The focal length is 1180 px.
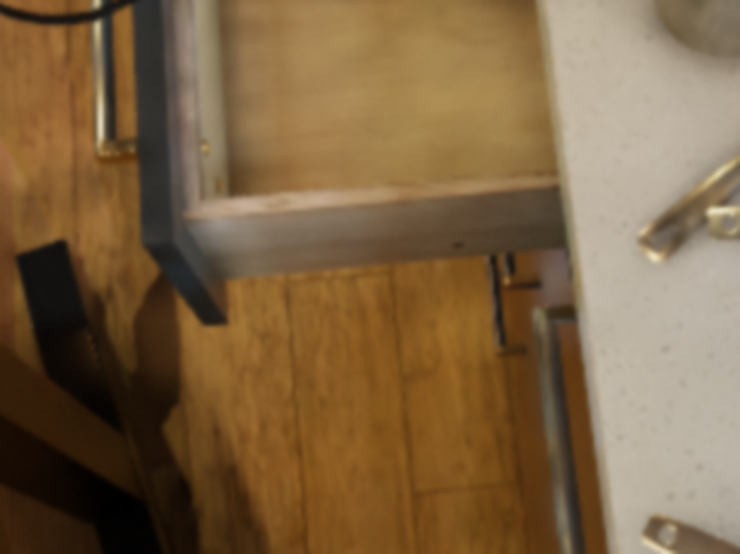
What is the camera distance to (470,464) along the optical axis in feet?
4.865

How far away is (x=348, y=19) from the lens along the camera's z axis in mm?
828

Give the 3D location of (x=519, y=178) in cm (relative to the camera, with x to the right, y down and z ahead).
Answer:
(8.8, -5.7, 68.7)

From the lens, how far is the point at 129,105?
66.25 inches

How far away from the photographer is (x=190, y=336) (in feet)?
5.144

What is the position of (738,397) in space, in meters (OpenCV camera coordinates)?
(0.184, 0.060, 0.569)

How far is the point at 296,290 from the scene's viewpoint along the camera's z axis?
157.7cm

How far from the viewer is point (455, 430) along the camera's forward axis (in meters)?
1.499

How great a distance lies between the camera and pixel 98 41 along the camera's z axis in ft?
2.432

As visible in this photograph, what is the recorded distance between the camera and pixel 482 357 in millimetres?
1527

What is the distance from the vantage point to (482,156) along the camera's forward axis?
0.788 metres

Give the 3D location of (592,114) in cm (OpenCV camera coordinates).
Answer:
(11.9, -8.6, 62.5)
